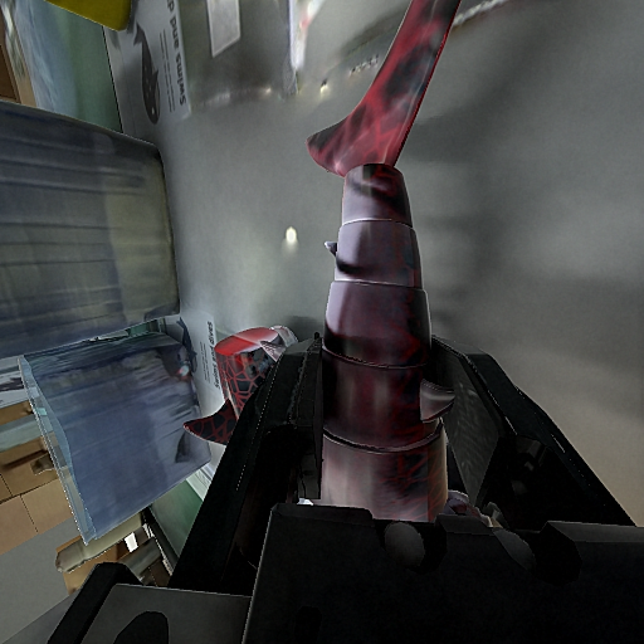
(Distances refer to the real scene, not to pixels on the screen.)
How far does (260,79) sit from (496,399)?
0.224 meters

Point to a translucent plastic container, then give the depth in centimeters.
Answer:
(37, 398), 25.7 centimeters

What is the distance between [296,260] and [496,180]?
4.86 inches

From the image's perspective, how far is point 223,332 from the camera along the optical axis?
288 mm

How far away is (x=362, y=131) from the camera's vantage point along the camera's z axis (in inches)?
3.41

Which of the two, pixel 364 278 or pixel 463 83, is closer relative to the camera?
pixel 364 278

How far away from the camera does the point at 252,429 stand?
0.061m

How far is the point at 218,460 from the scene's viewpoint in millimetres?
388

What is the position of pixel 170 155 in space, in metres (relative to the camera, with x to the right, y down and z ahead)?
(-0.152, -0.167, 0.270)

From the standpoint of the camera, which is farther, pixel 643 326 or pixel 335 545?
pixel 643 326

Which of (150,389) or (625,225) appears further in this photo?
(150,389)

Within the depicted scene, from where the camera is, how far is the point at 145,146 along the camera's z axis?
27.1cm

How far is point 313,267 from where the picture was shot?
7.27 inches

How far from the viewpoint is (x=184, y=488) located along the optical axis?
2.151 feet

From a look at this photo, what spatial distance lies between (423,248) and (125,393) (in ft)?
1.143

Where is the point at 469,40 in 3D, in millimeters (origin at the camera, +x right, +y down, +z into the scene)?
(58, -110, 105)

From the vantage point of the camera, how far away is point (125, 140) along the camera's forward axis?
10.08 inches

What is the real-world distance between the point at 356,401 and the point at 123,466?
36.6cm
